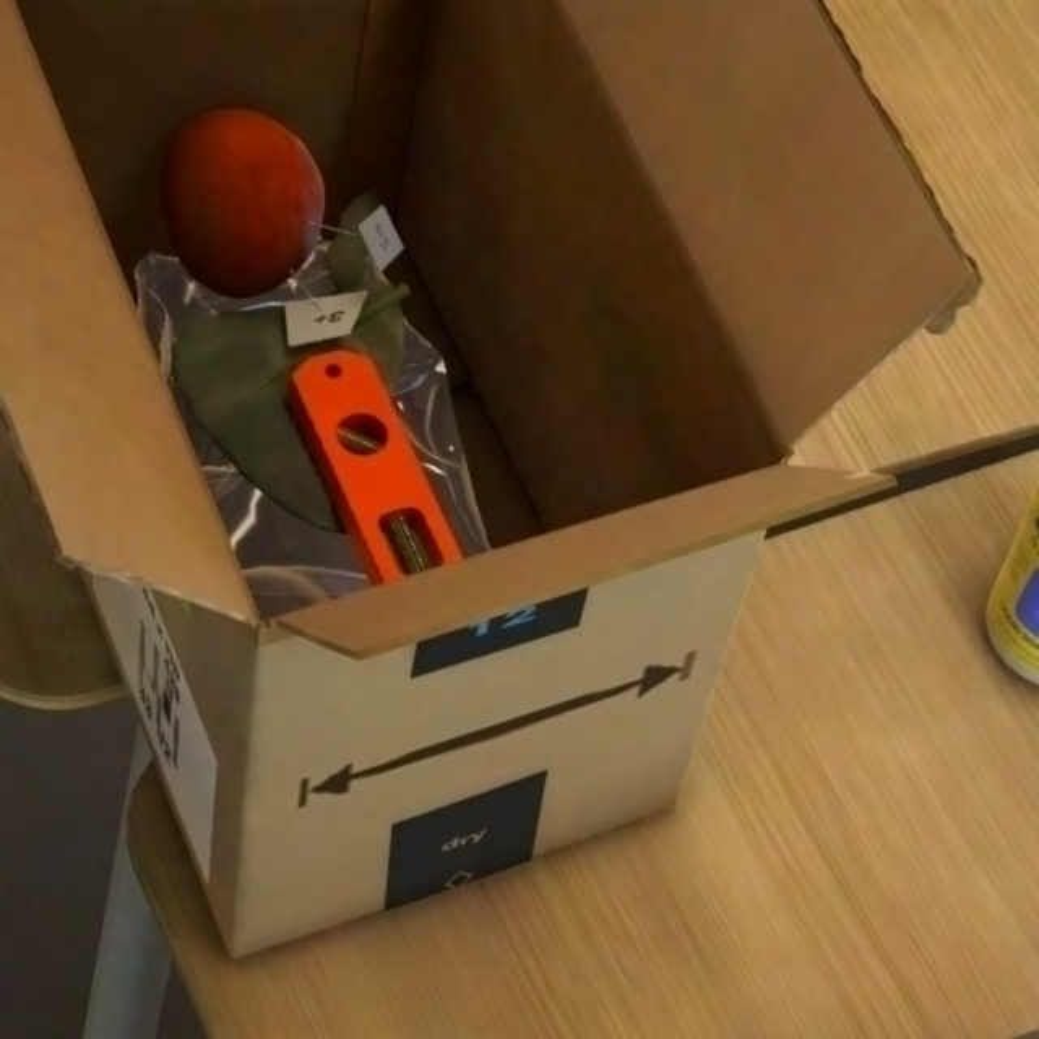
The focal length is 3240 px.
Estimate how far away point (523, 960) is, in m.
1.346
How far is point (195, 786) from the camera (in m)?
1.293
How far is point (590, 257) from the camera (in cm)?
131.7
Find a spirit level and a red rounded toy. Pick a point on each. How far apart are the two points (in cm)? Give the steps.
Spirit level: pixel (357, 478), depth ≈ 133.6 cm
Red rounded toy: pixel (273, 192), depth ≈ 137.8 cm
Difference across the image ≈ 12.8 cm
Depth difference = 137.8 − 133.6 = 4.2 cm
Distance = √(difference across the image² + depth difference²) = √(12.8² + 4.2²) = 13.5 cm
